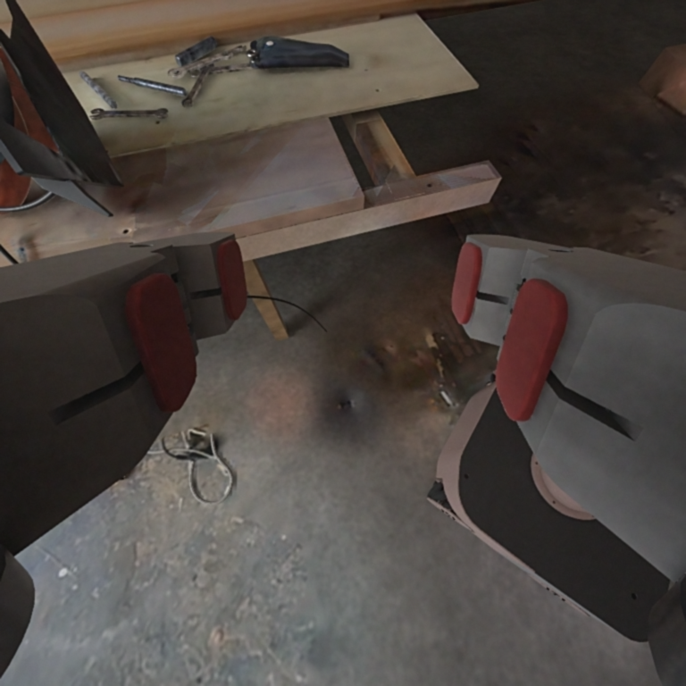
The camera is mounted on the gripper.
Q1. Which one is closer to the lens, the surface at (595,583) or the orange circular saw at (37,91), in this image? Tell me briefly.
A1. Looks like the orange circular saw at (37,91).

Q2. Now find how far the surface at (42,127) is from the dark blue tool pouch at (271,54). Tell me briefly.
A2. Approximately 36.9 centimeters.

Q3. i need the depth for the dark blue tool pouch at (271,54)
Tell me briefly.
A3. Roughly 49.2 centimeters from the viewpoint.

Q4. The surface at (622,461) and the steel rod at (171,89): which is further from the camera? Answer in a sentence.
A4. I'd go with the steel rod at (171,89).

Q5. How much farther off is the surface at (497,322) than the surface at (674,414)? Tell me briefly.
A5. 6.5 centimeters farther.

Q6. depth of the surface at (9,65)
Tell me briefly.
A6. 34.9 centimeters.

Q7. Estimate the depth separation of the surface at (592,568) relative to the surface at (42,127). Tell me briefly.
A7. Close to 24.6 centimeters.

